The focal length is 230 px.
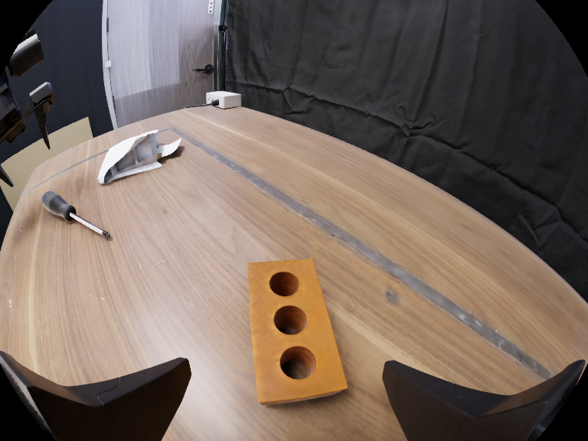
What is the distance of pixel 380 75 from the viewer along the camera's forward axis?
0.462 meters

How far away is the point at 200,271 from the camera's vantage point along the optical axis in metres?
0.194

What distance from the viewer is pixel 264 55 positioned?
2.067ft

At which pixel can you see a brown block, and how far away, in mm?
(293, 287), 166 mm

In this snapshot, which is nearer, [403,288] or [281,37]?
[403,288]

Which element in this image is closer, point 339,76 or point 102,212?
point 102,212

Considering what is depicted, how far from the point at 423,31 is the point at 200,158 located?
56.5 centimetres

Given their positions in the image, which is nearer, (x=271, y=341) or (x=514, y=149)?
(x=271, y=341)

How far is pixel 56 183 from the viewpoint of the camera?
287 millimetres

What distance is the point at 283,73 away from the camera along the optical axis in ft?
2.029

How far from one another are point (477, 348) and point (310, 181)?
0.306 meters

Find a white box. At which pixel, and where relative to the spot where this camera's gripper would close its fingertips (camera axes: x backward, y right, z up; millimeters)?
(230, 98), offset (-564, -203, 467)

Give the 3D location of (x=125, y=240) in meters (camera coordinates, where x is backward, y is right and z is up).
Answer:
(-0.208, -0.193, -0.023)

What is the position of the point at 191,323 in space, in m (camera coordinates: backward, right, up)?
(-0.154, -0.082, -0.082)

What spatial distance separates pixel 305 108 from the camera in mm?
626

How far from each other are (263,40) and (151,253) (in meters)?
0.762

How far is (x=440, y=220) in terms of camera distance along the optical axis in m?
0.290

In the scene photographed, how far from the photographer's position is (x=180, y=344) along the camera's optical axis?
13.9cm

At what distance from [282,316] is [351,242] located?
0.414ft
